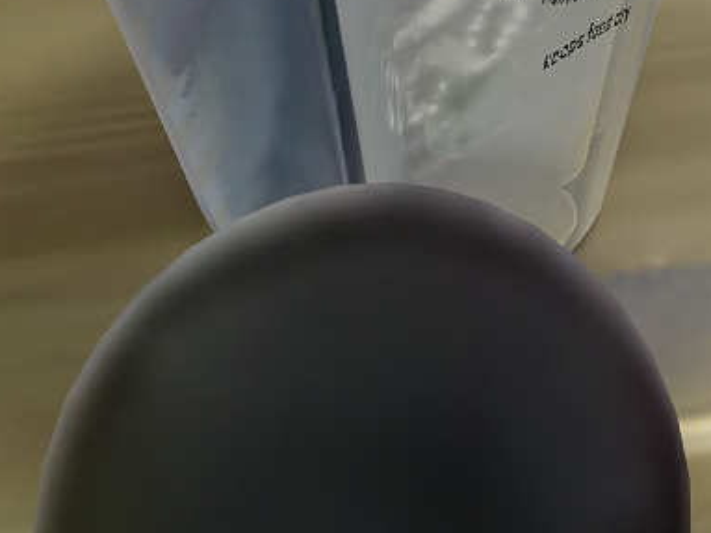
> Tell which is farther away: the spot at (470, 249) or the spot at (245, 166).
spot at (245, 166)
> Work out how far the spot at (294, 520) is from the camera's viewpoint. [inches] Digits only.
2
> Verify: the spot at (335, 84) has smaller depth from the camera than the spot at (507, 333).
no
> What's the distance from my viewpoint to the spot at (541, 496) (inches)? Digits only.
2
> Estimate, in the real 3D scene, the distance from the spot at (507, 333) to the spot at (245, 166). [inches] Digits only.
5
